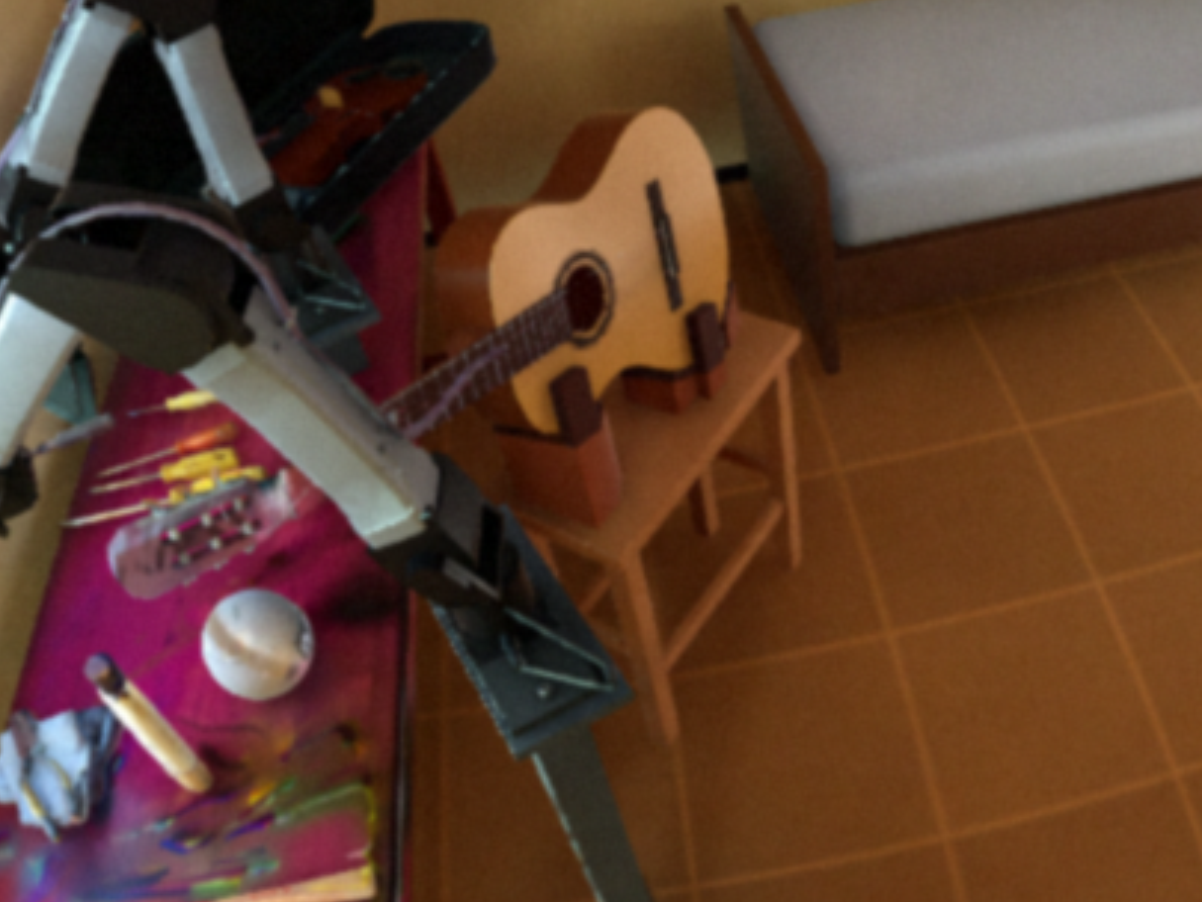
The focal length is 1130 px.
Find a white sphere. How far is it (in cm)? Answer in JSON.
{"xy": [241, 657], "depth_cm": 98.4}
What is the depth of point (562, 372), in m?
1.374
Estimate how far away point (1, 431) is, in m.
0.737
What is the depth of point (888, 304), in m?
2.202
